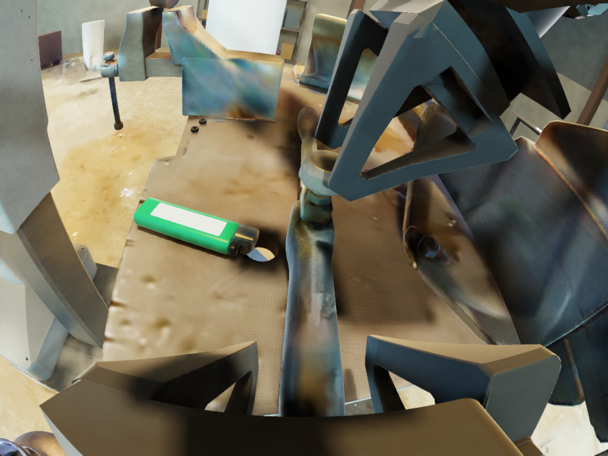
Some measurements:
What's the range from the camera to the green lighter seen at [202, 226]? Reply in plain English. The picture puts the green lighter seen at [202, 226] at a depth of 162 mm.
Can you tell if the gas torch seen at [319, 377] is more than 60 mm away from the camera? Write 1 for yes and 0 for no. 1
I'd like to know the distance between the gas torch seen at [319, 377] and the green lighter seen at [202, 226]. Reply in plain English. distance from the gas torch seen at [319, 377] to the green lighter seen at [202, 226] is roughly 110 mm
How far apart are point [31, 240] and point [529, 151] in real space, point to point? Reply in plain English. The estimated distance from point [529, 151] to point [31, 240] is 714 mm.
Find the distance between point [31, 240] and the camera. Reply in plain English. Point [31, 240] appears at a camera distance of 355 mm.
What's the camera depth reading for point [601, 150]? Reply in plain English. In this image, the depth of point [601, 150] is roughly 92 mm.
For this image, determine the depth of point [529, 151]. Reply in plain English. Relative to the camera, point [529, 151] sits at a depth of 154 mm.
